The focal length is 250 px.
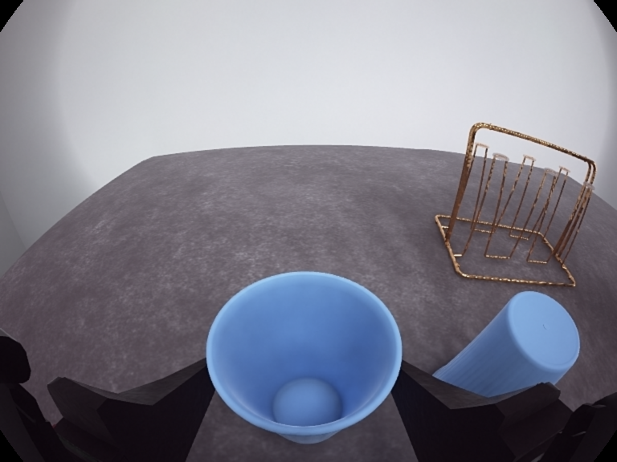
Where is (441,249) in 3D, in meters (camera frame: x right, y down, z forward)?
(0.180, 0.024, 0.310)

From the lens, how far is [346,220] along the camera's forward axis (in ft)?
1.223

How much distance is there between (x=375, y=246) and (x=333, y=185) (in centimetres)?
20.3

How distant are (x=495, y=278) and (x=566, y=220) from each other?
1.351 ft

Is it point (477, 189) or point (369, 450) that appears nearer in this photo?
point (369, 450)

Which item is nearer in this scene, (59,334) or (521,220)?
(59,334)

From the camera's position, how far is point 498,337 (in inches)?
3.71

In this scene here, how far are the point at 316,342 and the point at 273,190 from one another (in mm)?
361

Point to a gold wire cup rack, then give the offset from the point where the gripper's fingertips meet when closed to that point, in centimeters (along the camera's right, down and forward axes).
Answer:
(549, 170), offset (28.0, -13.9, 7.5)

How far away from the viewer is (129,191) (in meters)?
0.512

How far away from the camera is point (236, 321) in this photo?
0.111 metres

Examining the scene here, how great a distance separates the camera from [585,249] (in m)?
0.284

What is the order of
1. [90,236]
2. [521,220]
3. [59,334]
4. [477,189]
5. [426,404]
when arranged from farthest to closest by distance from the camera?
[477,189], [521,220], [90,236], [59,334], [426,404]

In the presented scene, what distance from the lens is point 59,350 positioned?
0.157m

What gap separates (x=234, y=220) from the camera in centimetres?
37.7

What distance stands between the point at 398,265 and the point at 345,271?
6.6cm

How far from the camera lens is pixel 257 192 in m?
0.463

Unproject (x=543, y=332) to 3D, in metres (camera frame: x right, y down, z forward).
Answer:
(0.118, 0.051, 0.080)
